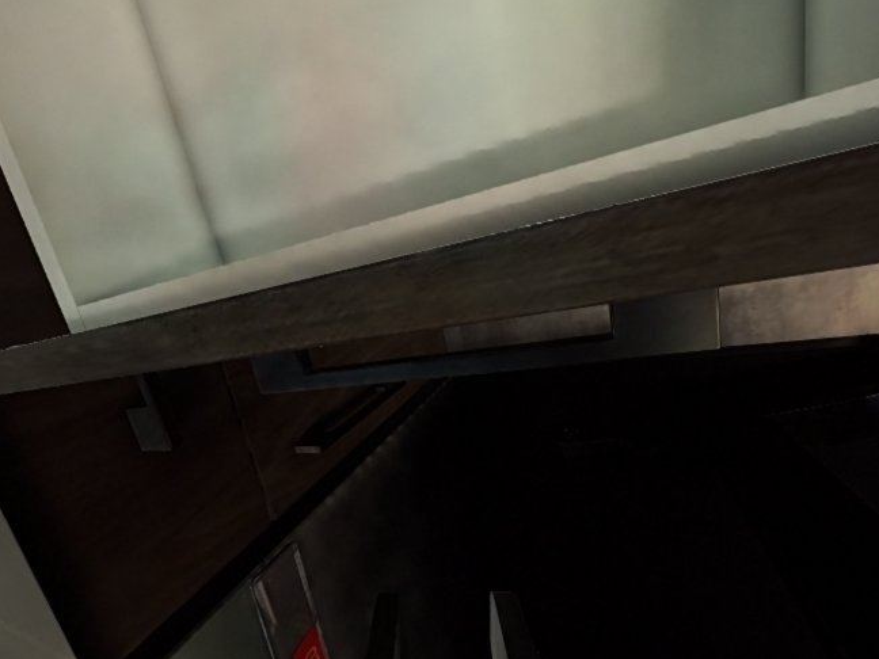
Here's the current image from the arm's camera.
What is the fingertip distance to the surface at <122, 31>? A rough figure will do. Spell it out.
Thirty-three centimetres
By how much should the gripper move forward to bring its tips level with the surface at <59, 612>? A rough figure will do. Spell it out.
Ten centimetres
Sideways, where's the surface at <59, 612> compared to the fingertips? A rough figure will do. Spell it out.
Twenty-three centimetres left
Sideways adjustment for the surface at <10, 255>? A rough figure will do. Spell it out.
Twenty-five centimetres left
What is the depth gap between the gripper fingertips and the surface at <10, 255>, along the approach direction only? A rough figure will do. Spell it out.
Thirteen centimetres
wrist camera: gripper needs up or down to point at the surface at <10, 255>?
Up
